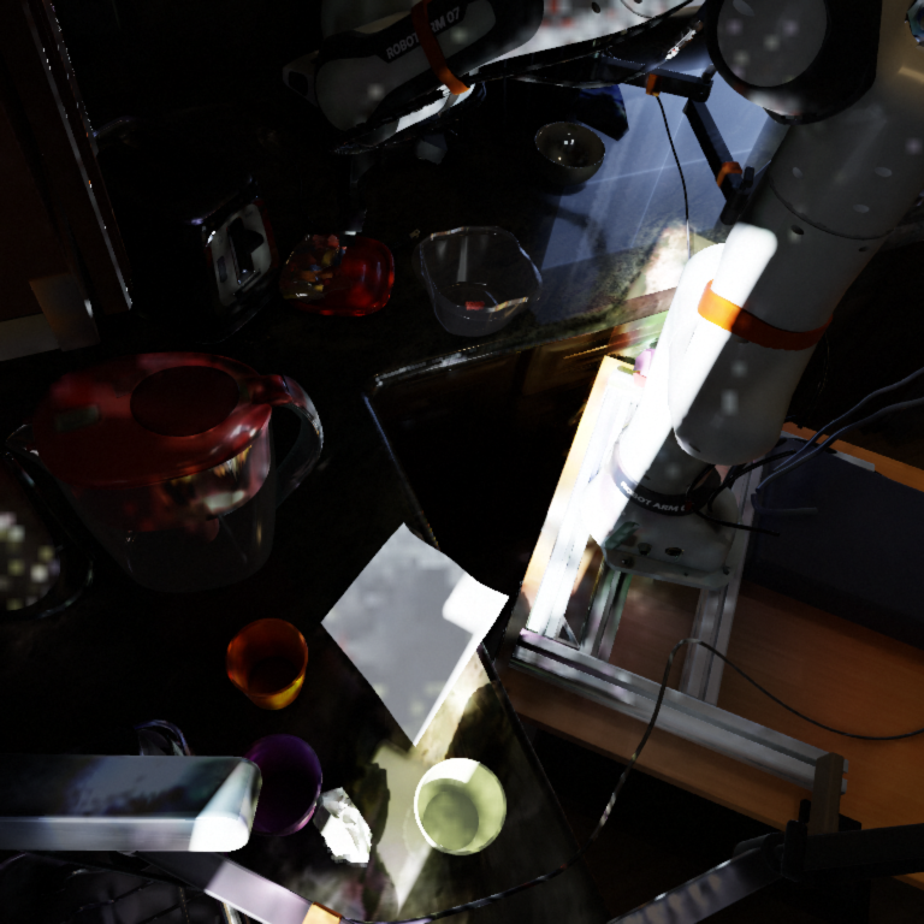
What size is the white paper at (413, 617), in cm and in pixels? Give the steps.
Real size: about 17.0 cm
Opposite edges: (369, 682), (453, 561)
Apparent size = sqrt((453 - 369)^2 + (682 - 561)^2) = 147 px
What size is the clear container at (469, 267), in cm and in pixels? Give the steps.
Real size: about 15.8 cm
Opposite edges: (454, 228), (503, 327)
Apparent size = sqrt((503 - 454)^2 + (327 - 228)^2) = 110 px
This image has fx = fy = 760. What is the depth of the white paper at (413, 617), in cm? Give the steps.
Depth = focal length * real size / apparent size = 760 * 17.0 / 147 = 87.9 cm
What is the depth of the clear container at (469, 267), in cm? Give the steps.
Depth = focal length * real size / apparent size = 760 * 15.8 / 110 = 109.2 cm
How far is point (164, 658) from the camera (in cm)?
80.5
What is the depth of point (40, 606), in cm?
81.8
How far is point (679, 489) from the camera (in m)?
0.890
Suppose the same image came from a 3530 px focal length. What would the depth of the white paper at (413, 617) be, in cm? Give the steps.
Depth = focal length * real size / apparent size = 3530 * 17.0 / 147 = 408.2 cm
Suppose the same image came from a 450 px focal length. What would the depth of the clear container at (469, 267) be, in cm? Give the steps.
Depth = focal length * real size / apparent size = 450 * 15.8 / 110 = 64.6 cm
